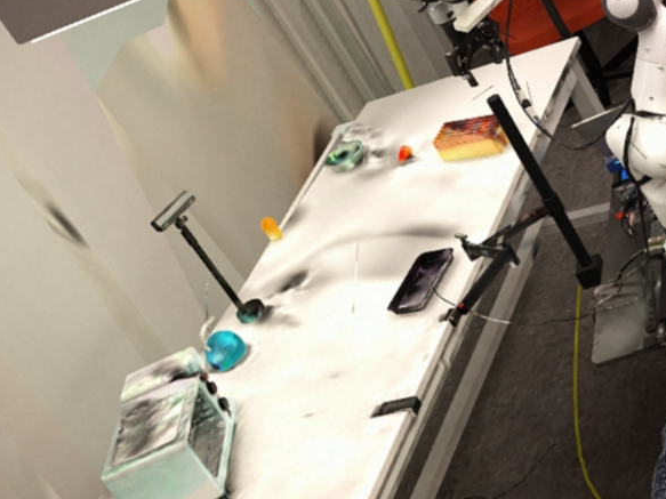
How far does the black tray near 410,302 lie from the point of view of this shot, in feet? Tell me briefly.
14.5 feet.
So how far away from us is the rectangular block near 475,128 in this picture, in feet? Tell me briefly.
16.0 feet or so.
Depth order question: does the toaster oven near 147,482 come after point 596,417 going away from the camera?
No.
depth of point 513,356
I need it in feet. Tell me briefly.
Somewhere near 17.9 feet.
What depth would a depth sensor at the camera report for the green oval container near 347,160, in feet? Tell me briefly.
Estimated at 17.3 feet.
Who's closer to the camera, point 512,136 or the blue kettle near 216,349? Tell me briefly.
Point 512,136 is nearer the lens.
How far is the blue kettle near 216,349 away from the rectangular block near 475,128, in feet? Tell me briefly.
Looks like 3.2 feet.
